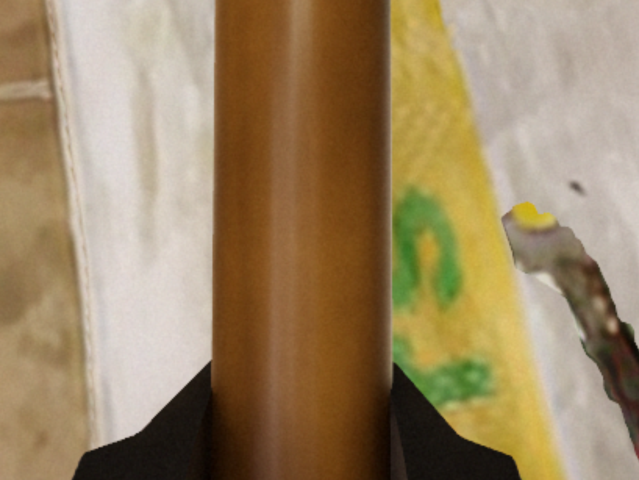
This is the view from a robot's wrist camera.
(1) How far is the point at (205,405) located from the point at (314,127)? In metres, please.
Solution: Approximately 0.039 meters.
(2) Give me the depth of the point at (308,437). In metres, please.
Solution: Approximately 0.104 meters.
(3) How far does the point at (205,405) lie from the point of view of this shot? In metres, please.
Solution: Approximately 0.107 meters.
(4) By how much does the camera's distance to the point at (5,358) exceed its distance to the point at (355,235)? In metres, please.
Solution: Approximately 0.088 meters.
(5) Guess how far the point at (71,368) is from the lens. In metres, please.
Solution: Approximately 0.195 meters.
